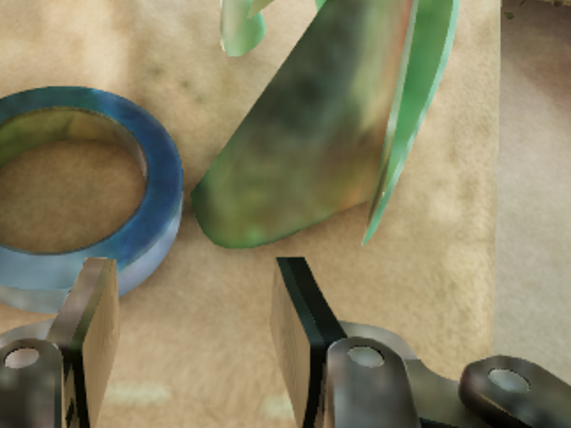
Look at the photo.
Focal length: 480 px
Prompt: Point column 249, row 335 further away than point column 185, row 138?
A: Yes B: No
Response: B

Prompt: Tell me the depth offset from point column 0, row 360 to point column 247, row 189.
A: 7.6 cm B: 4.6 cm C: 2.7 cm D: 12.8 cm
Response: D

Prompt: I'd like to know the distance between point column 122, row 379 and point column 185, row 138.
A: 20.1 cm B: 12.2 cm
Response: B

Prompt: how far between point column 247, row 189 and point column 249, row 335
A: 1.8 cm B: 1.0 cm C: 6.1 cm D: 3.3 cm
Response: C

